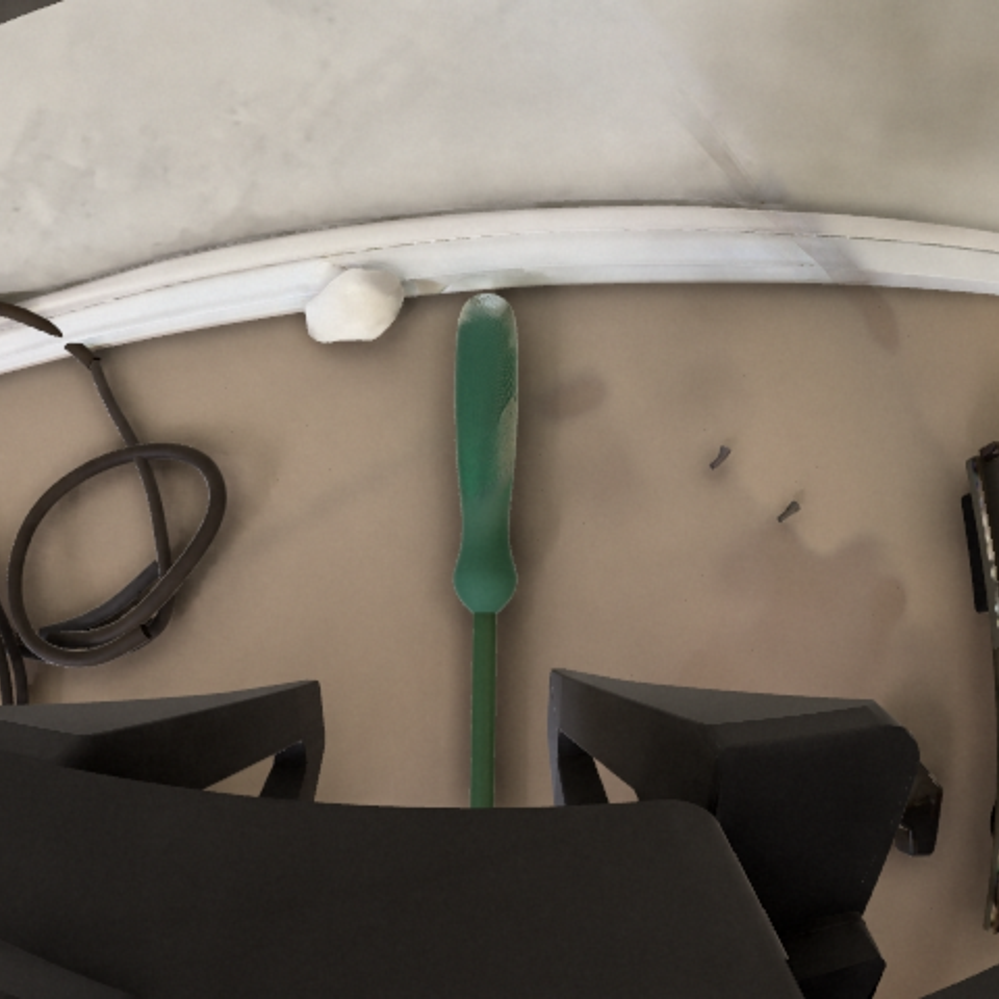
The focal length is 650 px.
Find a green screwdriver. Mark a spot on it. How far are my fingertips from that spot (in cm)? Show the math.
Where the fingertips would meet: at (434, 707), depth ~ 11.9 cm
Green screwdriver: at (498, 386), depth ~ 20.8 cm
Forward = object depth - fingertip depth = 20.8 - 11.9 = 8.9 cm
Right of the fingertips ~ 1.6 cm
Down from the fingertips ~ -7.7 cm
Total distance = sqrt(forward**2 + right**2 + down**2) = sqrt(8.9**2 + 1.6**2 + (-7.7)**2) = 11.9 cm
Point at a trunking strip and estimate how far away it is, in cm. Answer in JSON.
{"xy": [175, 269], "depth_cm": 23.5}
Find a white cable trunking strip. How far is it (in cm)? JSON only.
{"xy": [856, 257], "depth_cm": 23.7}
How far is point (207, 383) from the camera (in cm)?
23.3
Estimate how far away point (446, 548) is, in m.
0.214
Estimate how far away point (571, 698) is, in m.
0.093
